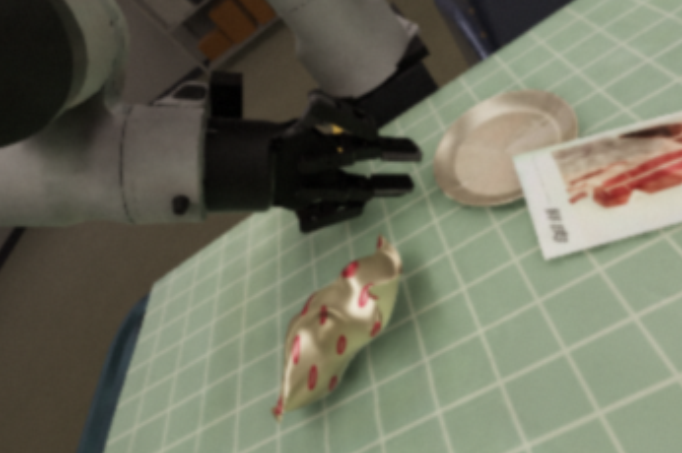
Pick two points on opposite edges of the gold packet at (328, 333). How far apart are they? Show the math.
Real span ≈ 13.1 cm
Edges: (279, 395), (395, 251)
Span in the image = √((395 - 279)² + (395 - 251)²) = 185 px
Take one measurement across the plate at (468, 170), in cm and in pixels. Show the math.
Real span ≈ 13.9 cm
Edges: (452, 198), (550, 92)
Span in the image = √((550 - 452)² + (198 - 92)²) = 144 px
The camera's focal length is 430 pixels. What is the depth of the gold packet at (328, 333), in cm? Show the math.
Depth = focal length × real span / span in the image = 430 × 13.1 / 185 = 30.4 cm
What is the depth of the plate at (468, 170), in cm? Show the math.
Depth = focal length × real span / span in the image = 430 × 13.9 / 144 = 41.5 cm
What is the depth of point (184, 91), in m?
0.354
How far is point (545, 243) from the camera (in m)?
0.315
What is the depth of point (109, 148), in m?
0.276
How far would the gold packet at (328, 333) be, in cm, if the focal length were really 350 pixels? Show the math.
Depth = focal length × real span / span in the image = 350 × 13.1 / 185 = 24.8 cm
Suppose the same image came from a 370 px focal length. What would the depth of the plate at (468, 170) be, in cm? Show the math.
Depth = focal length × real span / span in the image = 370 × 13.9 / 144 = 35.7 cm
